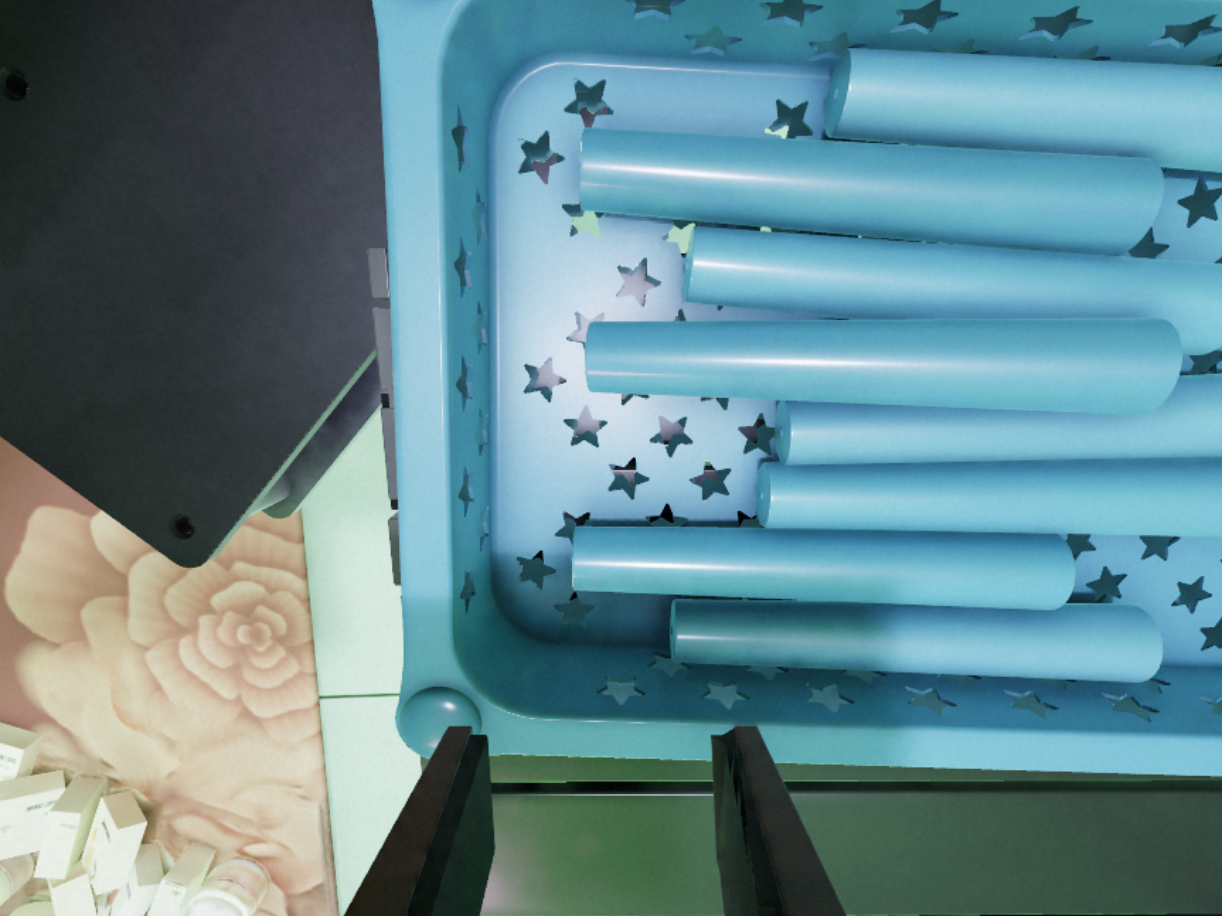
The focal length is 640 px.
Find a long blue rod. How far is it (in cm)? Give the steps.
Position in the image: (967, 204)
Endpoints: (579, 176), (1159, 208)
Apparent size = √((1159 − 579)² + (208 − 176)²) = 581 px
Actual size ≈ 13.0 cm
Depth = focal length × actual size / apparent size = 640 × 13.0 / 581 = 14.3 cm
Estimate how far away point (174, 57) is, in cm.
26.5
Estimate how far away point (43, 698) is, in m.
0.738
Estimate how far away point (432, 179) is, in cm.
12.9
